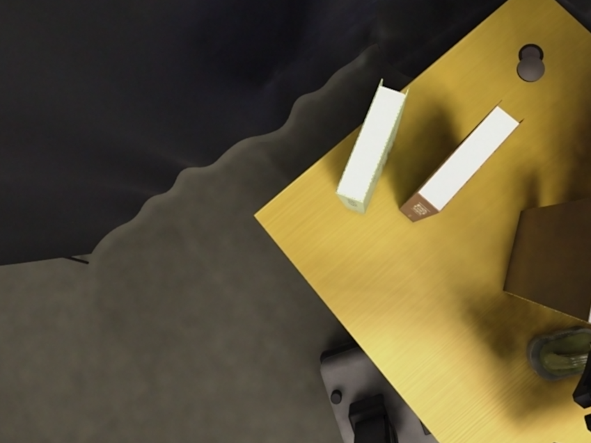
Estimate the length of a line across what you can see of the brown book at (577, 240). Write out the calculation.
Physical size: about 16.9 cm
Edges: (561, 313), (587, 198)
Size in pixels = sqrt((587 - 561)^2 + (313 - 198)^2) = 118 px
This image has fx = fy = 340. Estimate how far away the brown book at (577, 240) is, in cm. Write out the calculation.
Depth = focal length * physical size / size in pixels = 340 * 16.9 / 118 = 48.7 cm
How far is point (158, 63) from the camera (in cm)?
89.2
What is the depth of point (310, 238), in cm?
73.2
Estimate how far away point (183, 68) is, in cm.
96.0
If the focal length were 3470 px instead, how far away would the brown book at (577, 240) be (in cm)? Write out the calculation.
Depth = focal length * physical size / size in pixels = 3470 * 16.9 / 118 = 497.0 cm
